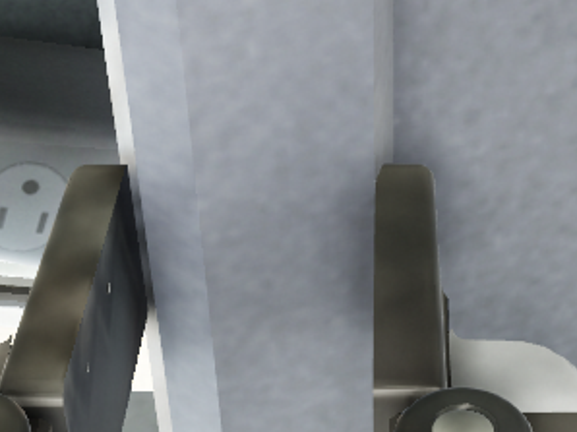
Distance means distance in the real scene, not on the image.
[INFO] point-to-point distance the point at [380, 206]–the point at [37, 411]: 4 cm
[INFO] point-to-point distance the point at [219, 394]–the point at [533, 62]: 5 cm
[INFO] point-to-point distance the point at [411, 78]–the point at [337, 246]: 2 cm
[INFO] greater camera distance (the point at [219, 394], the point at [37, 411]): the point at [219, 394]
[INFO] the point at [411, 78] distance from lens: 14 cm
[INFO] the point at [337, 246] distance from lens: 15 cm
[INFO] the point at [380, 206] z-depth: 14 cm
